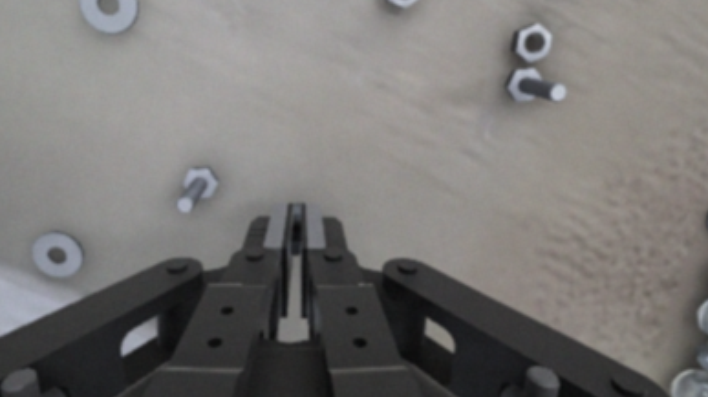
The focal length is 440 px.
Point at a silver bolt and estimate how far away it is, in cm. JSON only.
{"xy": [205, 180], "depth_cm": 17.0}
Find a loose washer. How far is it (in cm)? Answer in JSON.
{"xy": [75, 257], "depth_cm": 18.0}
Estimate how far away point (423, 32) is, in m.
0.163
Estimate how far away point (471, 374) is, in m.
0.091
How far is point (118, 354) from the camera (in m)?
0.090
